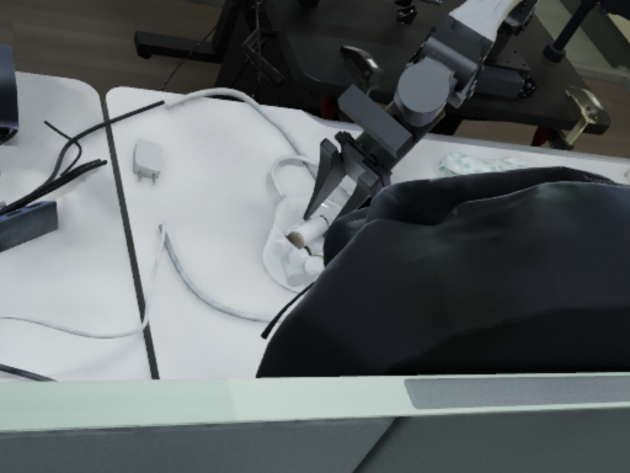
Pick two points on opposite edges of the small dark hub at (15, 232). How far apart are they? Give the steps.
True size ≈ 4.0 cm
Edge pixels: (8, 213), (20, 244)
Apparent size = √((20 − 8)² + (244 − 213)²) = 33 px
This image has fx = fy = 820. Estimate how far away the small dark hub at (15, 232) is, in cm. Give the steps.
Depth = focal length × true size ÷ apparent size = 820 × 4.0 ÷ 33 = 99.4 cm
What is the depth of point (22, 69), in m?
2.269
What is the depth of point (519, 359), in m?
0.483
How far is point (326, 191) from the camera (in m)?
1.031
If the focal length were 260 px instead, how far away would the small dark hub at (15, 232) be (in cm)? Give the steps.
Depth = focal length × true size ÷ apparent size = 260 × 4.0 ÷ 33 = 31.5 cm
